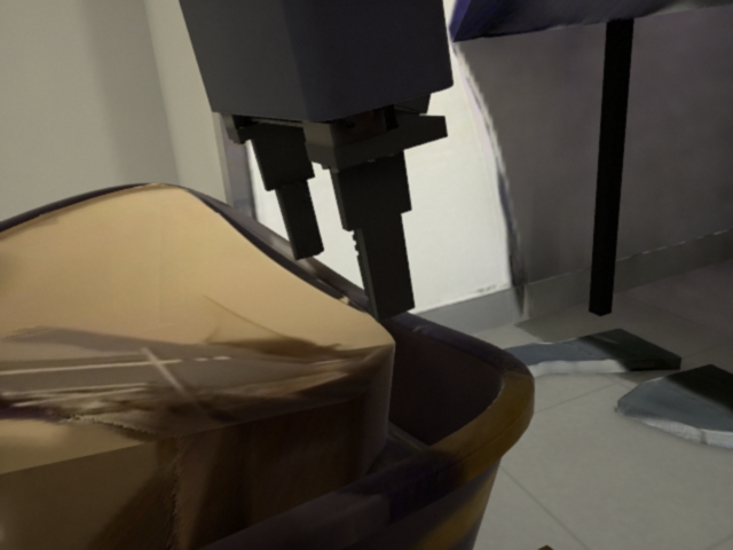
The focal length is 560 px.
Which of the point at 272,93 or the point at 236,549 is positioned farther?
the point at 236,549

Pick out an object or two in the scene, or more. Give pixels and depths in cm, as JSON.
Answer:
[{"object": "dark angular slab", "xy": [680, 406], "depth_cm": 83.5}]

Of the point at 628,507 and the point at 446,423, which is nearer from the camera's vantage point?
the point at 446,423

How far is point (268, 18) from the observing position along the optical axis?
0.153 m

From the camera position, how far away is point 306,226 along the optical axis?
27.7 centimetres

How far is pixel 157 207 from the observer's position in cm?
81.5

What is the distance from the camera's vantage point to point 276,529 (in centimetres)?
33.1

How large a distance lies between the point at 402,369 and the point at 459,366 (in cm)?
8.7

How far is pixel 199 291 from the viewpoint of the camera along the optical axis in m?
0.653

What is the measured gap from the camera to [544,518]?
2.229 feet

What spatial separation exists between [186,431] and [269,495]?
10.1 cm

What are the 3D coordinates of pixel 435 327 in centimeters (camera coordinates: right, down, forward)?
(7.1, 5.4, 57.3)

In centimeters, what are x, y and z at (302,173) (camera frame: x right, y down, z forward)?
(-3.1, -4.9, 27.1)

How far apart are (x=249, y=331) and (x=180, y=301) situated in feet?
0.320

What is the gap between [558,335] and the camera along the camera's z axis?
1.126 metres

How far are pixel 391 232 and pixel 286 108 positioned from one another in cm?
5.5

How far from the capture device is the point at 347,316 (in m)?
0.637

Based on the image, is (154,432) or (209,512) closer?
(154,432)
